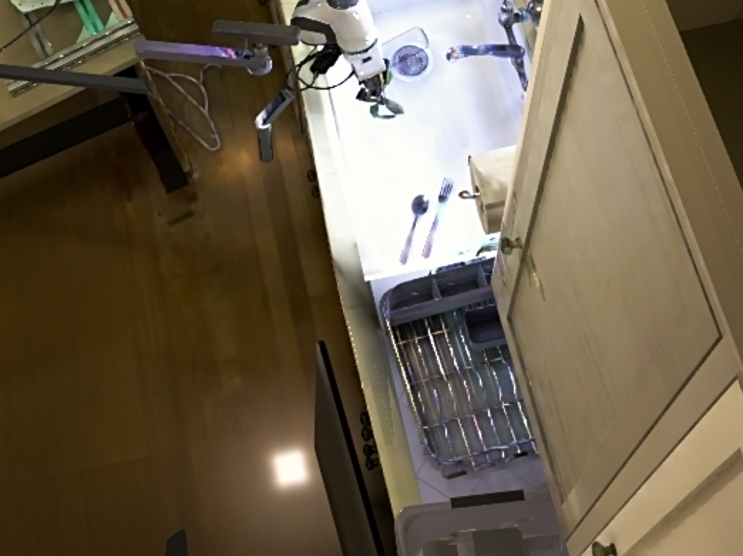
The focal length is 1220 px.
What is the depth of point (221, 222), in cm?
363.3
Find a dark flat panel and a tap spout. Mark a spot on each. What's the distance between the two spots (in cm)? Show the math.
Dark flat panel: at (360, 514), depth: about 267.4 cm
Tap spout: at (504, 49), depth: about 259.0 cm
Offset in the image plane: about 105.3 cm
Depth offset = 267.4 - 259.0 = 8.4 cm
Straight-line distance = sqrt(offset in the image plane^2 + depth offset^2) = sqrt(105.3^2 + 8.4^2) = 105.6 cm
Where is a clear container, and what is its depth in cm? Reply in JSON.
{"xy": [417, 43], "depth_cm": 296.9}
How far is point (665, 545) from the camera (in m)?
1.385
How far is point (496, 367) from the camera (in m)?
2.446
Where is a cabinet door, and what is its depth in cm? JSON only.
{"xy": [568, 300], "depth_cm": 161.7}
